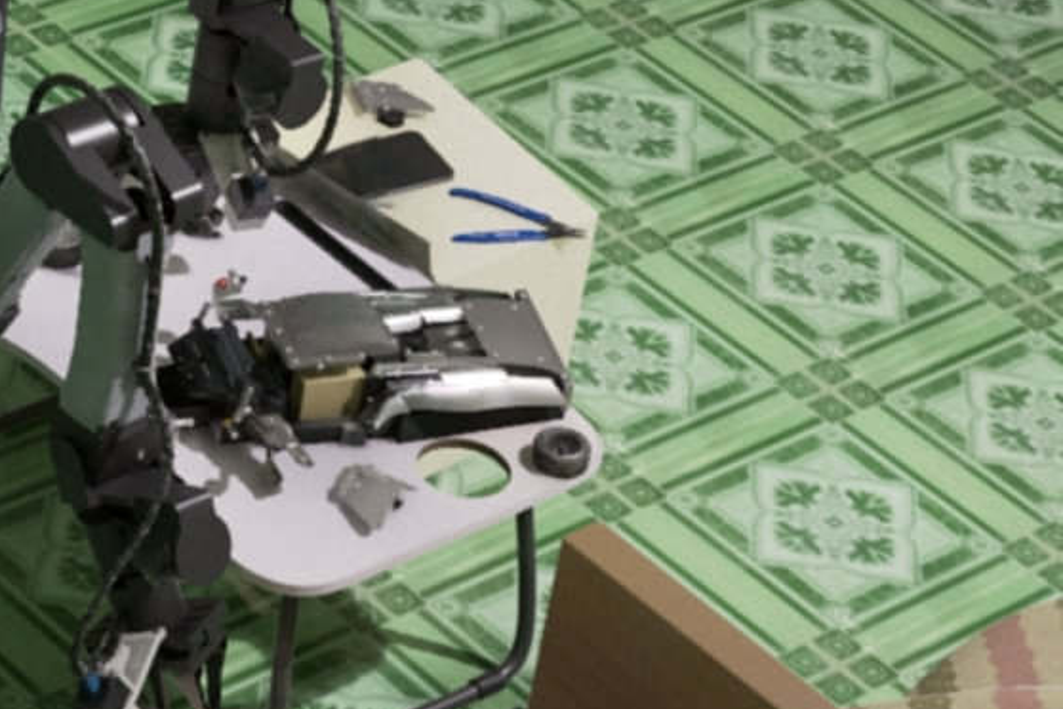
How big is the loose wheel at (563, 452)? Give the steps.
Actual span ≈ 4.9 cm
Edges: (531, 452), (590, 452)
Span in the image = 590 − 531 = 59 px
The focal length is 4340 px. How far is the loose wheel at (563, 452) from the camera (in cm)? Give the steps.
Depth = focal length × actual span ÷ span in the image = 4340 × 4.9 ÷ 59 = 360.4 cm
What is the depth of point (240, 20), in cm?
368.9
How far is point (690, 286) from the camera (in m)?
4.36
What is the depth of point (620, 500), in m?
4.04
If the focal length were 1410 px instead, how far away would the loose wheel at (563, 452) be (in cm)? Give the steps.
Depth = focal length × actual span ÷ span in the image = 1410 × 4.9 ÷ 59 = 117.1 cm
